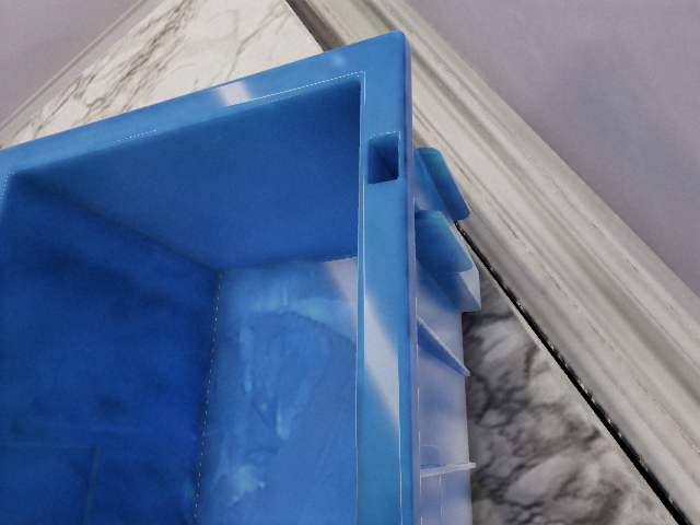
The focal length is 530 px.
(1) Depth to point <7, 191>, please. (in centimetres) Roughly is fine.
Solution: 18 centimeters.
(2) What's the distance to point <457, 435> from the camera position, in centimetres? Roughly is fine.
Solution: 19 centimeters.
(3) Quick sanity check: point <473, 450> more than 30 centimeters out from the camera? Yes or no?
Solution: No.
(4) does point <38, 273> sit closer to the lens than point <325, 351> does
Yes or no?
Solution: Yes.
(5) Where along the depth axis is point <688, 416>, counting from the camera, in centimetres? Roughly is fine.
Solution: 21 centimeters.
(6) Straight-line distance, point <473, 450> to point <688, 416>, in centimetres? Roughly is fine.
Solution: 9 centimeters.
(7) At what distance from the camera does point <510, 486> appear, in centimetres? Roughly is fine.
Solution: 19 centimeters.
